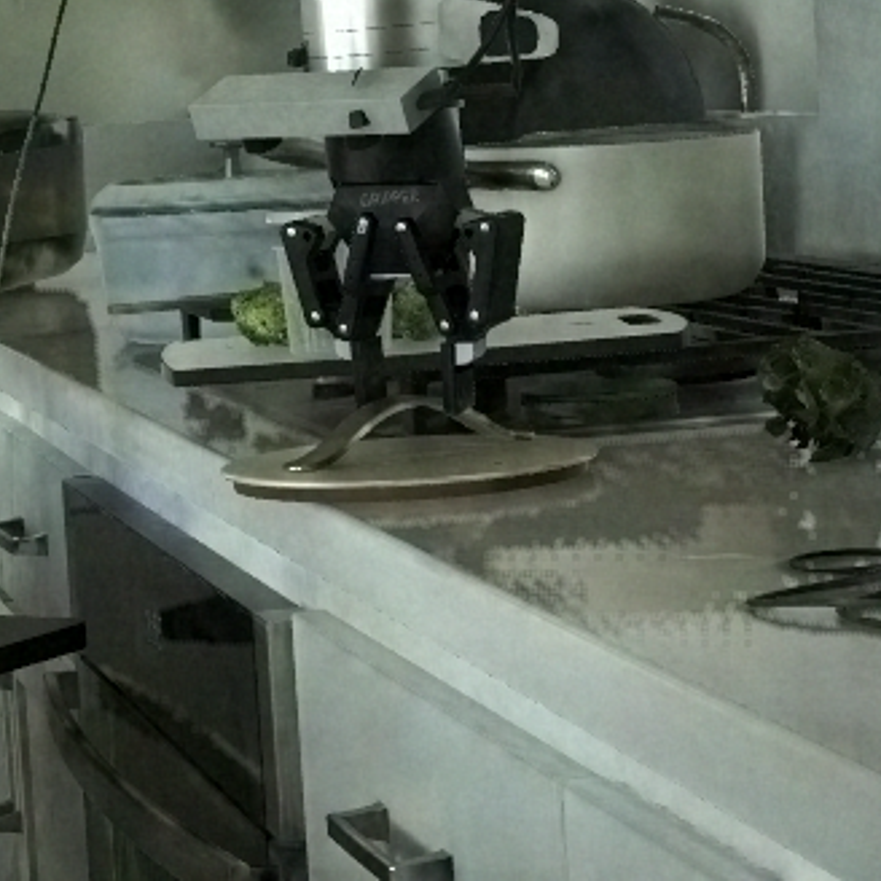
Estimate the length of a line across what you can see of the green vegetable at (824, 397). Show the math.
Real size ~ 6.0 cm
Endpoints: (824, 347), (824, 461)
Size in the image = 461 - 347 = 114 px
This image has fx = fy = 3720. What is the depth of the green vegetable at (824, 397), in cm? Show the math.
Depth = focal length * real size / size in the image = 3720 * 6.0 / 114 = 195.8 cm
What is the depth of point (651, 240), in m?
2.416
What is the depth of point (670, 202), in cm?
241.7
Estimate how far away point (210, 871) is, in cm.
215.0
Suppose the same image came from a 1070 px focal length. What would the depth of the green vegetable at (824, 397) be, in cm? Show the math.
Depth = focal length * real size / size in the image = 1070 * 6.0 / 114 = 56.3 cm
